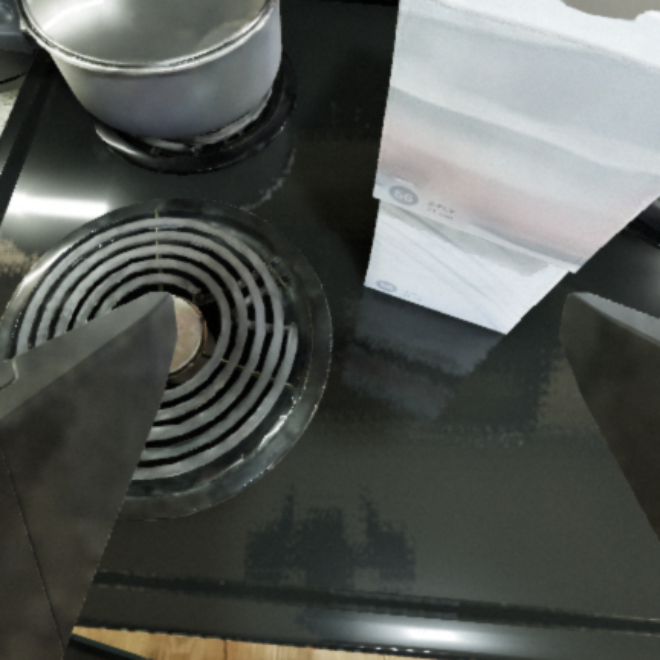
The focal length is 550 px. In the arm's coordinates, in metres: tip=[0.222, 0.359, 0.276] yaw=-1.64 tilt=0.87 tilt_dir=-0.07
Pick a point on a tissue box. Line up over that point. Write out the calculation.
Tissue box: pixel (543, 148)
Where the gripper would land: (336, 462)
Error right in the image ≈ 0.073 m
Error up in the image ≈ 0.089 m
Image right, in the arm's axes = (cos(yaw), sin(yaw)) = (cos(-1.64), sin(-1.64)) = (-0.069, -0.998)
Image up, in the arm's axes = (-sin(yaw), cos(yaw)) = (0.998, -0.069)
Move = error right · image right + error up · image up = 0.073 · (-0.069, -0.998) + 0.089 · (0.998, -0.069) = (0.084, -0.079) m
New position = tip + move = (0.222, 0.359) + (0.084, -0.079) = (0.306, 0.280) m
Length of the move = √(0.084² + (-0.079)²) = 0.115 m
Lined up before moving (within 0.02 m)? 0.115 ≥ 0.02, so no
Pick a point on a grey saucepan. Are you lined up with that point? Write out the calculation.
Grey saucepan: pixel (118, 106)
Where the gripper would land: (336, 462)
Error right in the image ≈ -0.160 m
Error up in the image ≈ 0.245 m
Image right, in the arm's axes = (cos(yaw), sin(yaw)) = (cos(-1.64), sin(-1.64)) = (-0.069, -0.998)
Image up, in the arm's axes = (-sin(yaw), cos(yaw)) = (0.998, -0.069)
Move = error right · image right + error up · image up = -0.160 · (-0.069, -0.998) + 0.245 · (0.998, -0.069) = (0.256, 0.143) m
New position = tip + move = (0.222, 0.359) + (0.256, 0.143) = (0.478, 0.502) m
Length of the move = √(0.256² + 0.143²) = 0.293 m
Lined up (within 0.02 m)? 0.293 ≥ 0.02, so no
